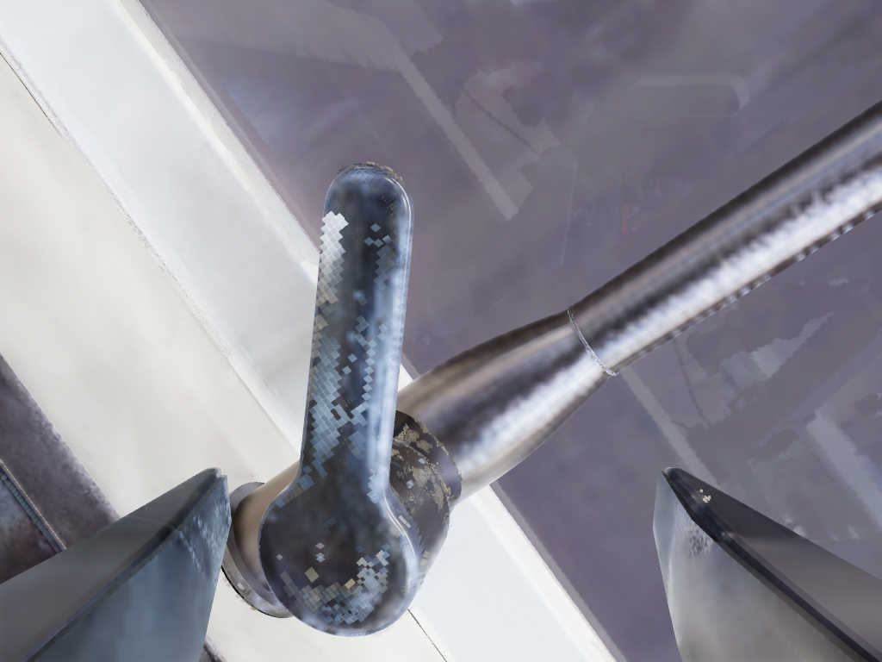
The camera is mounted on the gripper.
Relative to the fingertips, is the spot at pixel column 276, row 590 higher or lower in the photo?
lower
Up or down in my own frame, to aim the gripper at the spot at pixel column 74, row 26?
up
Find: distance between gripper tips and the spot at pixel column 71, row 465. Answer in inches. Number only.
7
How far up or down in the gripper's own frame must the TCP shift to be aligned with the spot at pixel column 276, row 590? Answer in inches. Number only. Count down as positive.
3
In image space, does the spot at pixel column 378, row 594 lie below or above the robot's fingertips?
below
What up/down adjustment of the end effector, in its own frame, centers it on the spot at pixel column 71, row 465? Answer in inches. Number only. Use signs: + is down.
2
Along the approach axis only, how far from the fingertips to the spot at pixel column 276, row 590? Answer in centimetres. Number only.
7
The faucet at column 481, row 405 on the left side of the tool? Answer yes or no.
no
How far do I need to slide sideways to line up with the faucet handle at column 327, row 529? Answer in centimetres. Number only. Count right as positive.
-3
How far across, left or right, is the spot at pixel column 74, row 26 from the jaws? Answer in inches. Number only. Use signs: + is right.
-6
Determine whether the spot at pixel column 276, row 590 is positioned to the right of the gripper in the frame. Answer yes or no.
no
